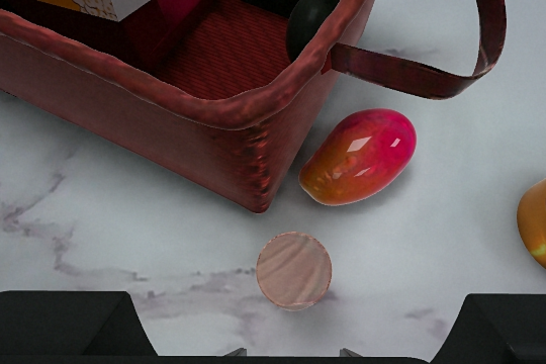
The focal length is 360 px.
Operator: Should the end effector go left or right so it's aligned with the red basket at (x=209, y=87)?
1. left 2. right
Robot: 1
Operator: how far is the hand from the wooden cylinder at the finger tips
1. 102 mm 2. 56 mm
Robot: 2
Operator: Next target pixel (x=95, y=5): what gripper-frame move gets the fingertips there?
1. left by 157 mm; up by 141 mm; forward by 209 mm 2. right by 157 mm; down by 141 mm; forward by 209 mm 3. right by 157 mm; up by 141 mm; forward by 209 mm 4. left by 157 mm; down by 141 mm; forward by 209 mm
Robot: 1
